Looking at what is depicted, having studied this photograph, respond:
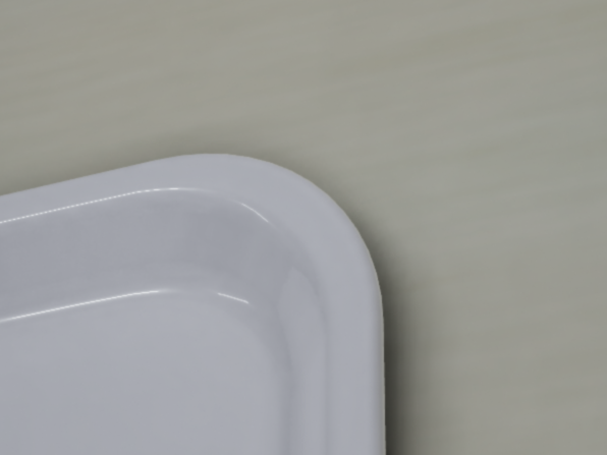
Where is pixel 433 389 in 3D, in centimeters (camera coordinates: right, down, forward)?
(1.6, 2.0, 19.4)

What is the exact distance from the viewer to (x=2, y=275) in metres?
0.221

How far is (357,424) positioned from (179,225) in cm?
4.5

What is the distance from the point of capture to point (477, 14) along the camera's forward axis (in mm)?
225

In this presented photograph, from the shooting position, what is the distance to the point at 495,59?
21.9 centimetres

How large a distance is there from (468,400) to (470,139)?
4.0cm

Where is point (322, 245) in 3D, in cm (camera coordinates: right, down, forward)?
(0.2, 0.2, 19.5)

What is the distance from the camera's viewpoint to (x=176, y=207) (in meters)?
0.210

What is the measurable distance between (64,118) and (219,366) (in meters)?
0.061

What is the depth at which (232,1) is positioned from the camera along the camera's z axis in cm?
24.6

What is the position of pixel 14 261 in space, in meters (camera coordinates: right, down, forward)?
(-0.041, 0.005, 0.219)

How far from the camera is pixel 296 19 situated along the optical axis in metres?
0.238

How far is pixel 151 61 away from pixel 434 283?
0.068 metres

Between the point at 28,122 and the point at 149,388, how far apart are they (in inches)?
2.42

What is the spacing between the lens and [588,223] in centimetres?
19.9

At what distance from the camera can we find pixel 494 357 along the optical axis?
0.634 feet

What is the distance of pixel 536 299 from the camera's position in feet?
0.641

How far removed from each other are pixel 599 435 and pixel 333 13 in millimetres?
84
